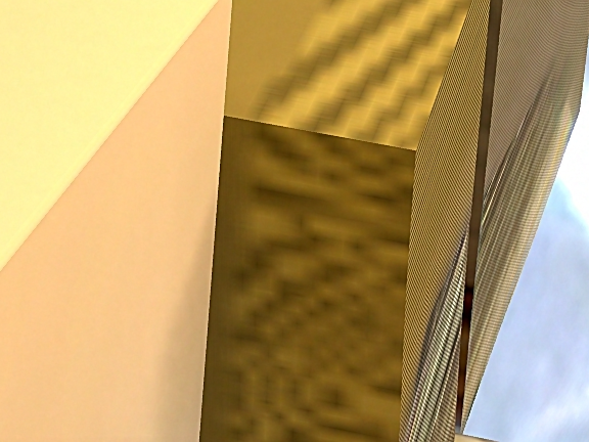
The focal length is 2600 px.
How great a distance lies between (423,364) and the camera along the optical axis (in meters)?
0.900

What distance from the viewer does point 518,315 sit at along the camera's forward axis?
5.443 feet

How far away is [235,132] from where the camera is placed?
0.801m

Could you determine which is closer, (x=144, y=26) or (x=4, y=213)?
(x=4, y=213)

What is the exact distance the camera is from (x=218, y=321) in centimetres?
83.4

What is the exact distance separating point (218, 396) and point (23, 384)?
0.744 feet

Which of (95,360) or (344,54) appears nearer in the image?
(95,360)

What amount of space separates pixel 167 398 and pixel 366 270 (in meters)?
0.080

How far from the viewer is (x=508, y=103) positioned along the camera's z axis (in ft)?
3.523

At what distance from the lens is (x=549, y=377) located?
166.2cm

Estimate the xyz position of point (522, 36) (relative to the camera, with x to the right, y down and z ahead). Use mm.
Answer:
(94, -77, 1080)

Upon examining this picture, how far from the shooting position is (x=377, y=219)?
802 mm

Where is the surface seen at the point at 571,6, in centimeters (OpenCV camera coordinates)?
(13.5, -10.5, 127.3)

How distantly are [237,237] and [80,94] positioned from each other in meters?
0.154

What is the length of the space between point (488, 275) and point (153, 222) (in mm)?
409

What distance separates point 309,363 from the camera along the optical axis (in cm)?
83.1

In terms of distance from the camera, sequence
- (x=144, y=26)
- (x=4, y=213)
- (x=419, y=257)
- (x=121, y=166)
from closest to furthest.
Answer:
(x=4, y=213) → (x=121, y=166) → (x=144, y=26) → (x=419, y=257)

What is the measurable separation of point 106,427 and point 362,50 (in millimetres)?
198

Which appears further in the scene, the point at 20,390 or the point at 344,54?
the point at 344,54

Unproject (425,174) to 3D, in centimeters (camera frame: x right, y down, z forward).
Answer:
(4.2, -1.5, 82.6)

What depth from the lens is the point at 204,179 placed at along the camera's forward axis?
0.769m

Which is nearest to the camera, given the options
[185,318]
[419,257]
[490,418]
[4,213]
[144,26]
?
[4,213]

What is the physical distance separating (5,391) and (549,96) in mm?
666
